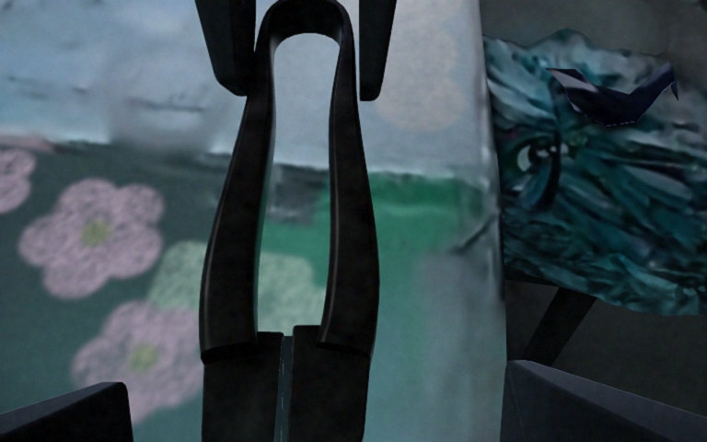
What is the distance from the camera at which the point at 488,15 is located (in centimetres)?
156.5

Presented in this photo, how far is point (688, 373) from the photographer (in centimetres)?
103.8

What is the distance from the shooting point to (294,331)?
0.081 meters

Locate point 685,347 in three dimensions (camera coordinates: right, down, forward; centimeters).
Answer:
(56.0, 21.4, 106.4)

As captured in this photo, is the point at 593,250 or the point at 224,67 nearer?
the point at 224,67

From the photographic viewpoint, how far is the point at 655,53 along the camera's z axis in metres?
1.483

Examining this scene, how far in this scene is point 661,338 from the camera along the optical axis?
1.073 meters

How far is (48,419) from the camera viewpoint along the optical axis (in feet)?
0.183

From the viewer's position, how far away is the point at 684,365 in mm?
1046

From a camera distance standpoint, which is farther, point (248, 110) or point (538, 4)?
point (538, 4)

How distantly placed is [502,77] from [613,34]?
1.090 metres

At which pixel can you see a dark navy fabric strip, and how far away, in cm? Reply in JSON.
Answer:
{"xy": [579, 96], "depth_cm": 60.2}

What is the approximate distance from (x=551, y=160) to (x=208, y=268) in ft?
1.814

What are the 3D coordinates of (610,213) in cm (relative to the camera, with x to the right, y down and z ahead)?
(24.1, -0.7, 59.1)

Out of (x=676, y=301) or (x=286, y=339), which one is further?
(x=676, y=301)

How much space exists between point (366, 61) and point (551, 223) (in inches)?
21.44

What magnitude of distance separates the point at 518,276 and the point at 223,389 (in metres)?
0.595

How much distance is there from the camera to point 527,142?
0.589m
